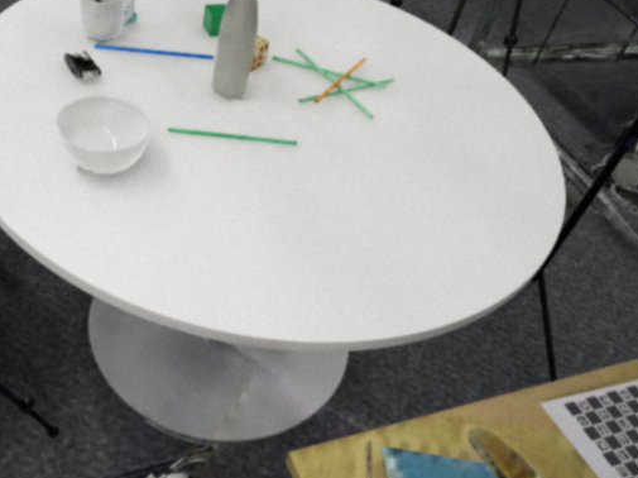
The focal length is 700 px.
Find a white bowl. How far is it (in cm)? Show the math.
Location: (91, 138)
Edges: (56, 134), (150, 134)
Size in pixels = 150 - 56 = 94 px
True size: about 14.6 cm
Distance = focal length * true size / size in pixels = 700 * 14.6 / 94 = 108.7 cm
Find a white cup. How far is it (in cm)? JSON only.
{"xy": [96, 23], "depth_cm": 140.3}
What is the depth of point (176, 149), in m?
1.246
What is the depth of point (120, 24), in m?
1.435
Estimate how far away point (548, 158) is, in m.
1.414
